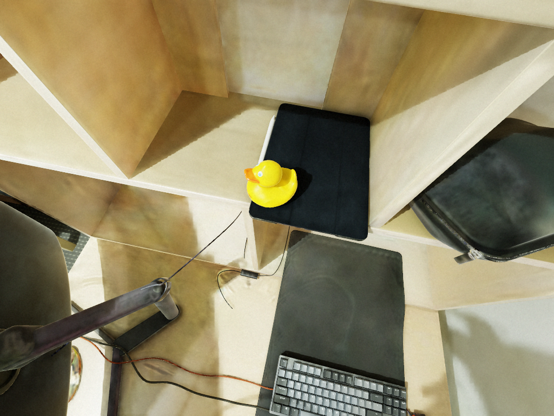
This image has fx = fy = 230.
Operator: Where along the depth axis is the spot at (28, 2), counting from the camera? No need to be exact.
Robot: roughly 20 cm
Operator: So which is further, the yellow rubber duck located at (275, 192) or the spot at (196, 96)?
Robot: the spot at (196, 96)
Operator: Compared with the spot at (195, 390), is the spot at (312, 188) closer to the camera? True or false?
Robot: true
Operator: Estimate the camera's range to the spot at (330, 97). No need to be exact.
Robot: roughly 42 cm
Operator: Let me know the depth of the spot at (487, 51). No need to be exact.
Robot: roughly 17 cm
